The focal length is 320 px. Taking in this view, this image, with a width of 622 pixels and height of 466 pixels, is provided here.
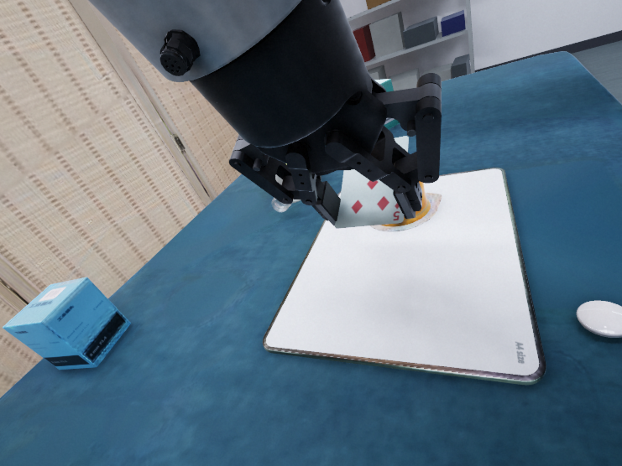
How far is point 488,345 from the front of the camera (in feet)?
0.744

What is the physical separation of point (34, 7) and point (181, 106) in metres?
0.350

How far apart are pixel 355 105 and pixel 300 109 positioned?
1.36 inches

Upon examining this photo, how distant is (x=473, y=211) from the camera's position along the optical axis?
13.95 inches

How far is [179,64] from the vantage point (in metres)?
0.103

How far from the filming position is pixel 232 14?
0.329 ft

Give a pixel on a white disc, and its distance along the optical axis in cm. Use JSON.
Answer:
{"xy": [620, 319], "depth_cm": 20.6}

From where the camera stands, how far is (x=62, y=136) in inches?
27.11

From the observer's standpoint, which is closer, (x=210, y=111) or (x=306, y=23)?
(x=306, y=23)

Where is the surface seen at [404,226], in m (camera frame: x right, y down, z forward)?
(0.109, -0.007, 0.372)

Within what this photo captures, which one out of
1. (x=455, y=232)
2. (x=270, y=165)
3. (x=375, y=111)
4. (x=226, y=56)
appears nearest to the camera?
(x=226, y=56)

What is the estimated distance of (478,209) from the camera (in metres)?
0.354

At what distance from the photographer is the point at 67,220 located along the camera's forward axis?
2.342ft

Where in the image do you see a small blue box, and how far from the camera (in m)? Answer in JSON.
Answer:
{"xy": [91, 330], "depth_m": 0.365}

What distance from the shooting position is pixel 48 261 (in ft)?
2.299

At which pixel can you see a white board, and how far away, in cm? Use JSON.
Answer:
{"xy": [382, 309], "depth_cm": 28.6}

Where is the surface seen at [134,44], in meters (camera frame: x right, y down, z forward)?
(-0.066, -0.070, 0.119)

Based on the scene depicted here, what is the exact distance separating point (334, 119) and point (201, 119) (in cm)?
97.0

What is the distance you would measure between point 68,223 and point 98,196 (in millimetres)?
86

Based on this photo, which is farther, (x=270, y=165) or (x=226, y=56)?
(x=270, y=165)
